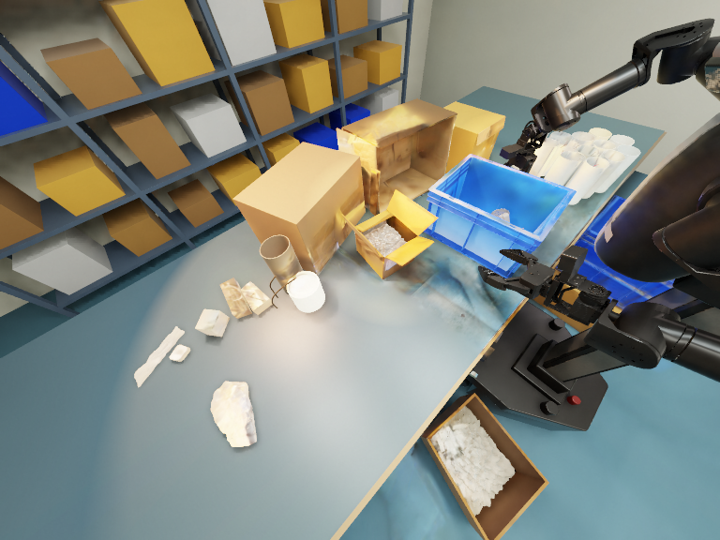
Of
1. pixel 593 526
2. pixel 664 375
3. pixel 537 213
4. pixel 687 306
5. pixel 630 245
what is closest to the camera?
pixel 630 245

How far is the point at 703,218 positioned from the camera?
0.35 meters

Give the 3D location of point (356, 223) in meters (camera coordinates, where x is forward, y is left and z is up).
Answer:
(1.088, 0.015, 0.215)

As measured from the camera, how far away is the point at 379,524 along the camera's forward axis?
3.531 ft

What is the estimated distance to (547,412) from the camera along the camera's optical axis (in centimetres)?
101.4

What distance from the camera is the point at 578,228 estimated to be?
1.00 metres

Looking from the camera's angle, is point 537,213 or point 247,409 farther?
point 537,213

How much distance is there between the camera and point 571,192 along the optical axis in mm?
806

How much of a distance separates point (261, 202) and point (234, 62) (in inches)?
59.28

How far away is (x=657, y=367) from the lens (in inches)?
54.01

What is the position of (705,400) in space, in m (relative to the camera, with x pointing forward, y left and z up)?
(1.270, -1.869, -0.707)

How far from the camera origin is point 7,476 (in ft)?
2.06

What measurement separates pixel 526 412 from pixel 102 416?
156.1cm

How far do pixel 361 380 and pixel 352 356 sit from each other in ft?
0.25

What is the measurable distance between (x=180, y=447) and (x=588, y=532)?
5.491 ft

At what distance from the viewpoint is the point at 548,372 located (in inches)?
40.77

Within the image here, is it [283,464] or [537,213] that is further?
[537,213]
